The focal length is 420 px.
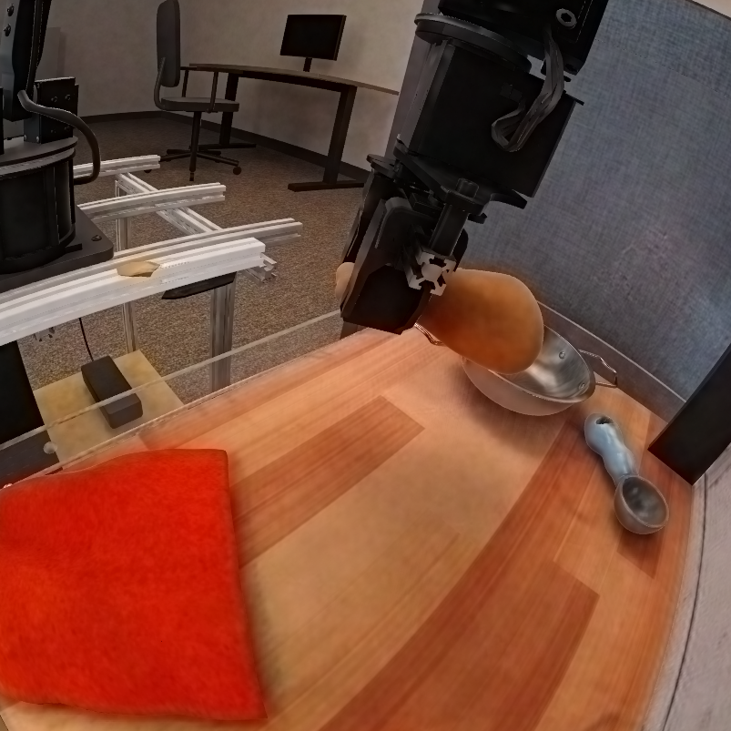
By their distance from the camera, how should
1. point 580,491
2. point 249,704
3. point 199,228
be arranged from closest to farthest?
point 249,704 → point 580,491 → point 199,228

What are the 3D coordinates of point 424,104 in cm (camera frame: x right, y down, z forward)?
(1.8, -7.8, 10.8)

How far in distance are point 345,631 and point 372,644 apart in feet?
0.03

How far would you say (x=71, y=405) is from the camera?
57.4 centimetres

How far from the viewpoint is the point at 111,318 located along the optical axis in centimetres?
104.0

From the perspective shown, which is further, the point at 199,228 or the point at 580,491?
the point at 199,228

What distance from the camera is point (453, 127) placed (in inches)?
4.35

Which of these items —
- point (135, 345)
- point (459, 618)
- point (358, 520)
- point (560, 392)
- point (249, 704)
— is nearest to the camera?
point (249, 704)

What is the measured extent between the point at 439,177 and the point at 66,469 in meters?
0.17

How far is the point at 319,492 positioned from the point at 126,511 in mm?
77

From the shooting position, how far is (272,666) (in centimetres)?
10.7

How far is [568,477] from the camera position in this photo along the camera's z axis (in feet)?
0.68

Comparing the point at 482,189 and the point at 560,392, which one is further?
the point at 560,392

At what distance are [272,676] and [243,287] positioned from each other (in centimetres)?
132.7

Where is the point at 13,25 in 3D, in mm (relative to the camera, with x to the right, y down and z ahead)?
(-213, -210, 130)

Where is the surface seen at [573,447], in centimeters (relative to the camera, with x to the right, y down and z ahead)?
(12.4, 4.9, 22.7)

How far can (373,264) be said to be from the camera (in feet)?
0.42

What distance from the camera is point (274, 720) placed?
93 millimetres

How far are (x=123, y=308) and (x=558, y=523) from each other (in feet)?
2.42

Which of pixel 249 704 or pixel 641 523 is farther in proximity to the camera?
pixel 641 523

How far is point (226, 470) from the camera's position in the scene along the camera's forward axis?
156mm

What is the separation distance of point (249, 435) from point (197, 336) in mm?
982

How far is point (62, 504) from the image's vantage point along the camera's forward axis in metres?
0.11
